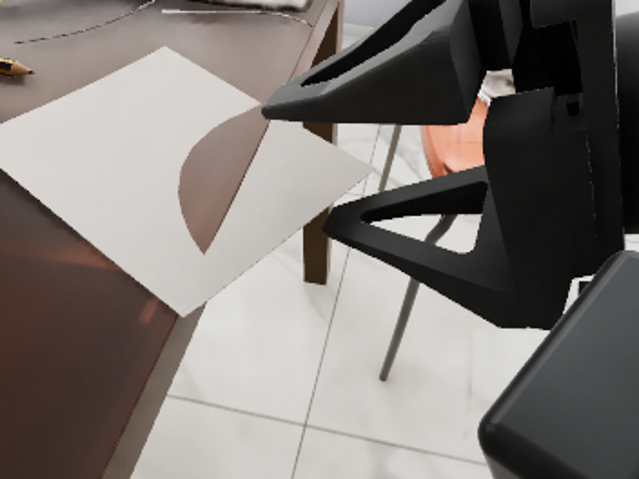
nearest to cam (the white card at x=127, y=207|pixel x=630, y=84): Pixel x=630, y=84
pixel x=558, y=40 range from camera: 14.5 cm
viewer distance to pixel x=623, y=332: 7.1 cm
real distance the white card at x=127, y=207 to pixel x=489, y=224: 12.2 cm
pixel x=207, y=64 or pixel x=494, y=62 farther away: Pixel x=207, y=64
